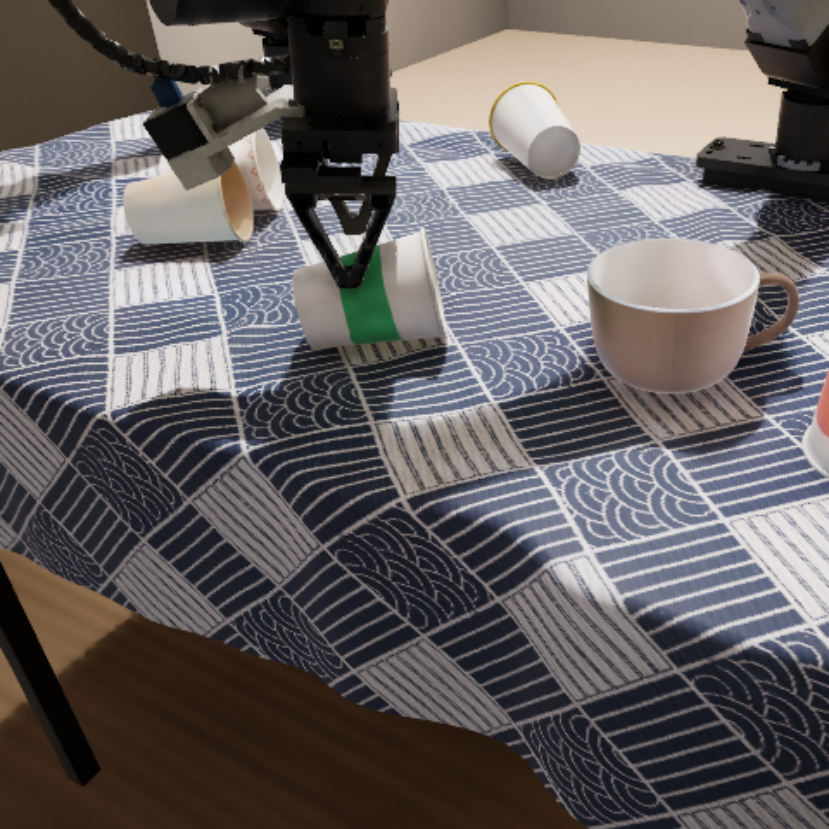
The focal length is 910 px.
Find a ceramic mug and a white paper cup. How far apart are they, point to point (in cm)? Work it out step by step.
Ceramic mug: pixel (636, 289), depth ≈ 61.1 cm
White paper cup: pixel (348, 320), depth ≈ 59.6 cm
Offset in the image plane ≈ 19.2 cm
Depth offset = 61.1 - 59.6 = 1.5 cm
Distance = √(offset in the image plane² + depth offset²) = √(19.2² + 1.5²) = 19.3 cm
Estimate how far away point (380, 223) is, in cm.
54.3
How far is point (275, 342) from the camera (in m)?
0.639
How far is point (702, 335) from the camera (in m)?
0.525
